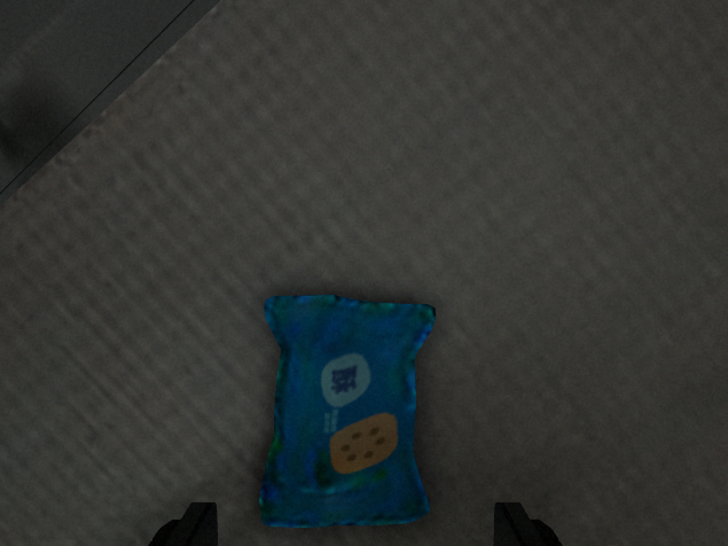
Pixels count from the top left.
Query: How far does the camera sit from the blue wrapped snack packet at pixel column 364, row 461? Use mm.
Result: 229
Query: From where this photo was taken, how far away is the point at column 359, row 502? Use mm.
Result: 234
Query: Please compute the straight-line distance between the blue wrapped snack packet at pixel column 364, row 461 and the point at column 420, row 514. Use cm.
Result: 3.8
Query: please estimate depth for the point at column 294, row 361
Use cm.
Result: 23.3
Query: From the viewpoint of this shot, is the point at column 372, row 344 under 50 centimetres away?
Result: yes
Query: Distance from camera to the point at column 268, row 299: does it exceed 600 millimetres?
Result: no
